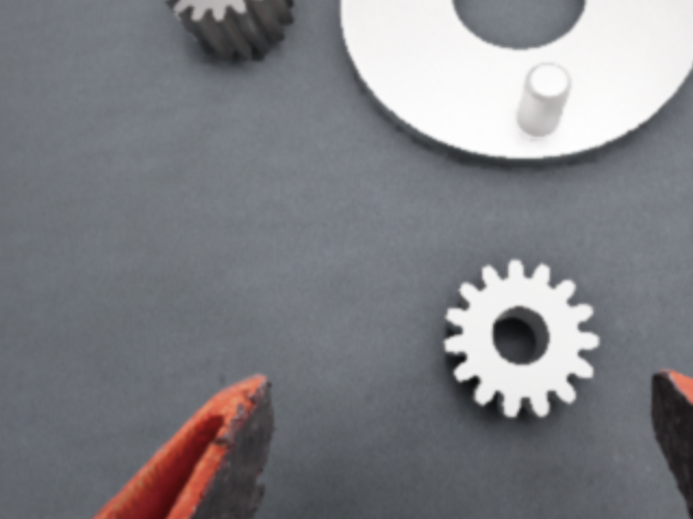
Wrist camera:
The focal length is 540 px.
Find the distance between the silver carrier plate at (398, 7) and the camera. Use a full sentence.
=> The silver carrier plate at (398, 7) has a depth from the camera of 19.5 centimetres.
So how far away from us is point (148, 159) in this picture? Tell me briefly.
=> Point (148, 159) appears at a camera distance of 21.1 centimetres.
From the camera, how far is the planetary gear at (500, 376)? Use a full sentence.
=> The distance between the lens and the planetary gear at (500, 376) is 14.4 centimetres.
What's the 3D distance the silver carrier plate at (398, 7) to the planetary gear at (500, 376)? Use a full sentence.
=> The real-world distance between the silver carrier plate at (398, 7) and the planetary gear at (500, 376) is approximately 13.9 centimetres.
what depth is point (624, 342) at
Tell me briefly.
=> The camera sees point (624, 342) at a depth of 16.2 centimetres.
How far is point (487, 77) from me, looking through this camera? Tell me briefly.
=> Point (487, 77) appears at a camera distance of 18.1 centimetres.
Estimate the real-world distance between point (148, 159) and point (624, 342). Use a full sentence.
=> Point (624, 342) lies at a distance from point (148, 159) of about 17.8 centimetres.
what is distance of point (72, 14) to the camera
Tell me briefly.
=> Point (72, 14) appears at a camera distance of 23.3 centimetres.
